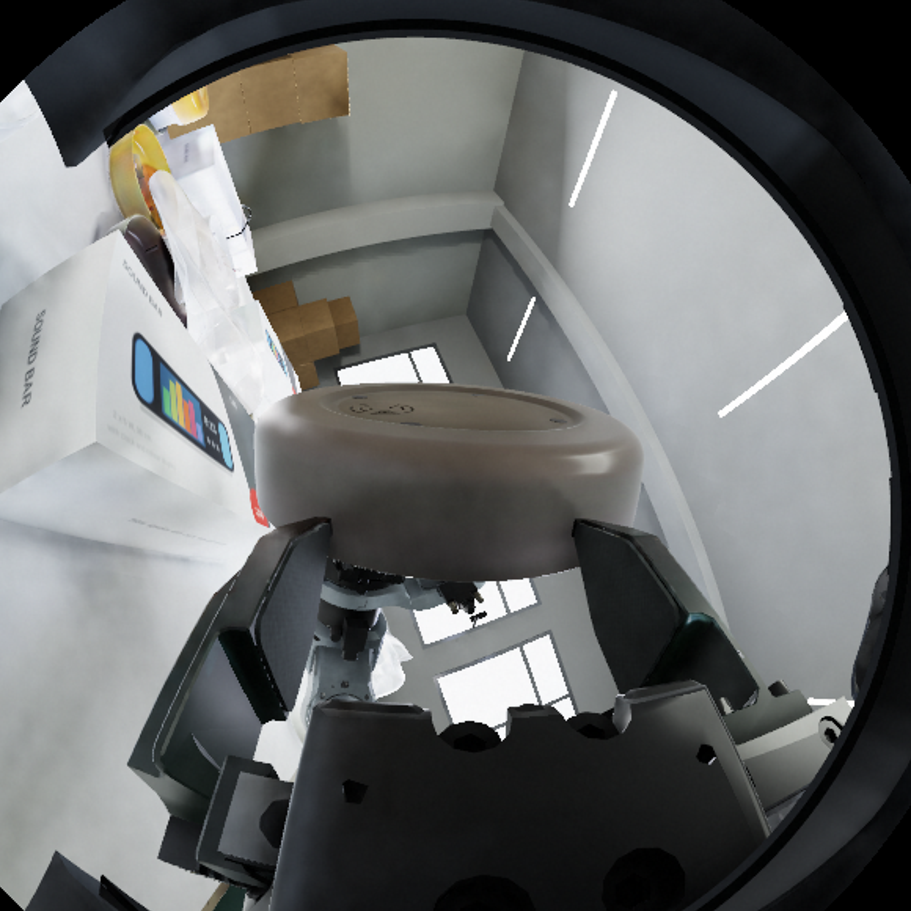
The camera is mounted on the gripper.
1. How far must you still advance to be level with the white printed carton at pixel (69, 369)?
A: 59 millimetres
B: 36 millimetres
B
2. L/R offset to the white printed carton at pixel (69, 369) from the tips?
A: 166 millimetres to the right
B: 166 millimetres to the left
B
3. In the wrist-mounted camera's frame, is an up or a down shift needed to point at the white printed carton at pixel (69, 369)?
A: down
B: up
B
